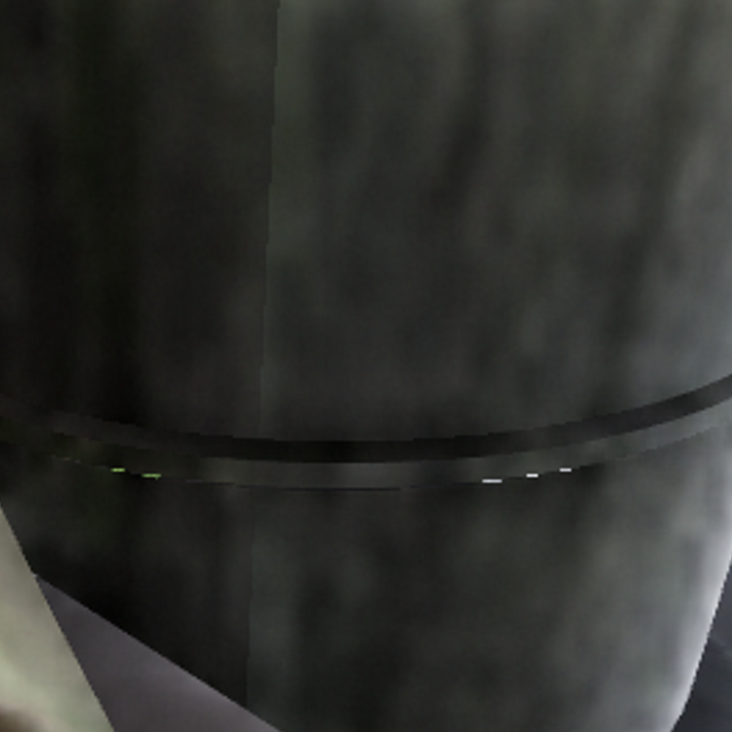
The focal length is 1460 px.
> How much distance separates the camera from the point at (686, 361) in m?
0.224 metres
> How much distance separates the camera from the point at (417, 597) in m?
0.221 metres
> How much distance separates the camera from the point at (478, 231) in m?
0.197 metres
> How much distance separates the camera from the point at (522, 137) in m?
0.192 metres
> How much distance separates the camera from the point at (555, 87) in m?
0.191 metres
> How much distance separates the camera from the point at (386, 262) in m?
0.196 metres
